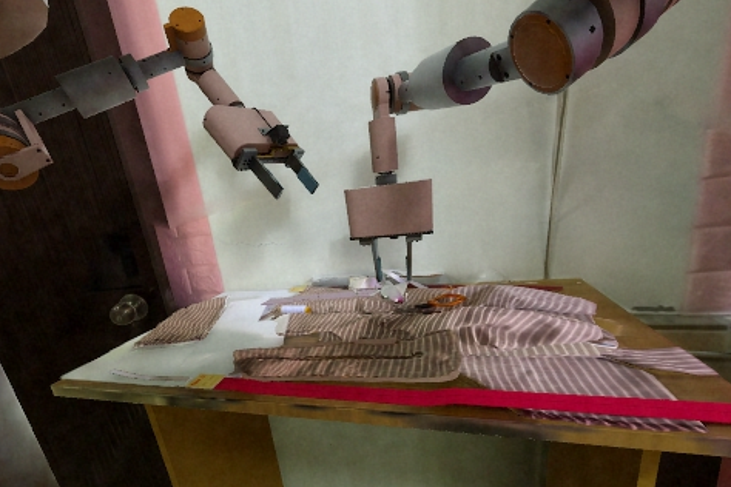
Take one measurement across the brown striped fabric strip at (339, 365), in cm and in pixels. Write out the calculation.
Actual size ~ 27.9 cm
Opposite edges: (242, 375), (460, 353)
Apparent size = sqrt((460 - 242)**2 + (375 - 353)**2) = 219 px
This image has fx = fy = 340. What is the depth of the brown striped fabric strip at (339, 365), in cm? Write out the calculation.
Distance = focal length * actual size / apparent size = 340 * 27.9 / 219 = 43.3 cm
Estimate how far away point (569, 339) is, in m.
0.385
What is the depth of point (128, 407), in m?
0.972
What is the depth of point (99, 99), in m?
0.523
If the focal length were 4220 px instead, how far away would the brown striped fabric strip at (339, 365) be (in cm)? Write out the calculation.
Distance = focal length * actual size / apparent size = 4220 * 27.9 / 219 = 537.6 cm
